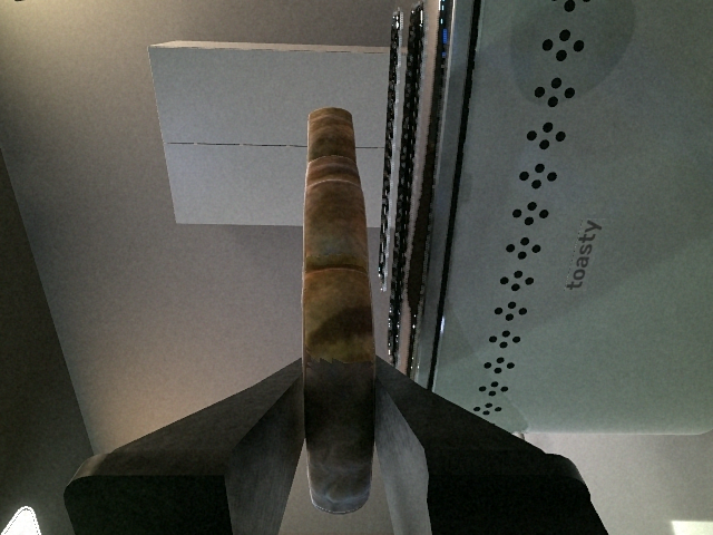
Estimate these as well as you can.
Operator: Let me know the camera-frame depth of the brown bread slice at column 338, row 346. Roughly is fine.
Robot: 13 centimeters or so.
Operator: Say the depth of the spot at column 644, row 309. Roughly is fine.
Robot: Close to 21 centimeters.
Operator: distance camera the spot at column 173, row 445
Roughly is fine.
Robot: The camera is 9 centimeters from the spot at column 173, row 445.
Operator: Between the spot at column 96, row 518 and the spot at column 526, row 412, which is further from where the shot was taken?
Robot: The spot at column 526, row 412 is further away.
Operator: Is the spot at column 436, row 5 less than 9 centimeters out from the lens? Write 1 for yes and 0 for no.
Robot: 0
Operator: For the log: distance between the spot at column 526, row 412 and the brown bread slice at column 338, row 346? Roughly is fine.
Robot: approx 15 centimeters
